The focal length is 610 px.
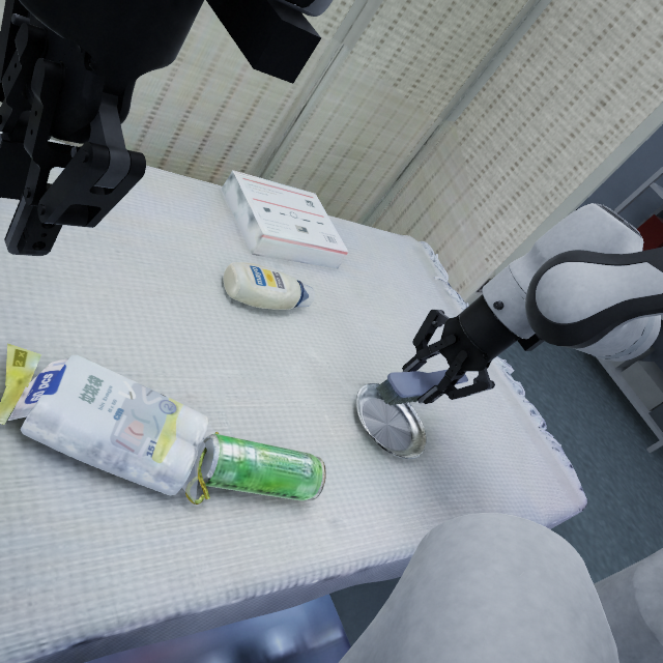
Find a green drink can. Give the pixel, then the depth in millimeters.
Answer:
(265,471), 676 millimeters

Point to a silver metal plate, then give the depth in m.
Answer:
(401, 442), 0.934 m

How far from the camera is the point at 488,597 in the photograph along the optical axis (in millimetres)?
265

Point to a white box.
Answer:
[287,209]

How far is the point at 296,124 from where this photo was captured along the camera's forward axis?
1.311 metres

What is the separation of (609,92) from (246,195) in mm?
848

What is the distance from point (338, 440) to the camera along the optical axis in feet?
2.808

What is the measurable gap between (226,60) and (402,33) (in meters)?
0.407

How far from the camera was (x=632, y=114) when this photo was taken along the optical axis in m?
1.293

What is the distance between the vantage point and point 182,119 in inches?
45.34

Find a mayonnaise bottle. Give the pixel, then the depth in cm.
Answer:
(259, 291), 91.0 cm

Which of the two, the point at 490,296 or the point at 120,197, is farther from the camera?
the point at 490,296

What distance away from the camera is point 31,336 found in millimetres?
675

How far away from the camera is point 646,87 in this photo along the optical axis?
127.3 centimetres

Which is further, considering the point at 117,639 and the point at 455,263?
the point at 455,263

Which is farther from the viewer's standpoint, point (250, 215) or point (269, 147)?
point (269, 147)

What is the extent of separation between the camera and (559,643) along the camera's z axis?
0.820 feet

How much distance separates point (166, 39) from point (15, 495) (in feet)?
1.499

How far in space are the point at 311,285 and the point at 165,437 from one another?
19.77 inches

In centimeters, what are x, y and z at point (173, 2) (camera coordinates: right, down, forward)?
(-6.3, -13.2, 24.4)

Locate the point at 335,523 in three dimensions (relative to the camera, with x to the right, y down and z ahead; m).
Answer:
(0.004, 0.237, 0.753)
